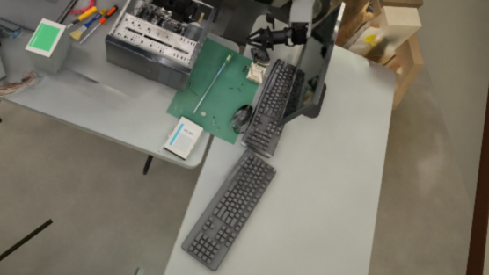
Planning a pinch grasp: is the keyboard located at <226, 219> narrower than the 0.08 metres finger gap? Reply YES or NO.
NO
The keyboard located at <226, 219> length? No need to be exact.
approx. 0.4 metres
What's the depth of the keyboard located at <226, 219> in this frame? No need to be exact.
approx. 1.5 metres
